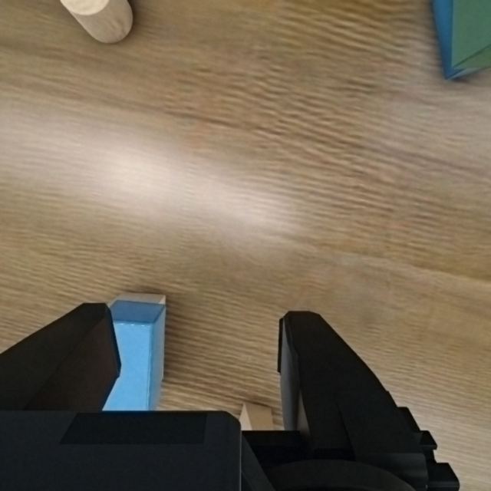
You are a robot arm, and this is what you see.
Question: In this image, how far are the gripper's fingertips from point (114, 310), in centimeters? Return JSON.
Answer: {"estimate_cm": 9.3}

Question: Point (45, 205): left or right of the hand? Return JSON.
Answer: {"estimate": "left"}

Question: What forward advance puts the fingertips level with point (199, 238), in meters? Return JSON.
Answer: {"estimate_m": 0.119}

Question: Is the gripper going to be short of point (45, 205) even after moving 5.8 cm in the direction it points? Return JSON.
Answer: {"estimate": true}

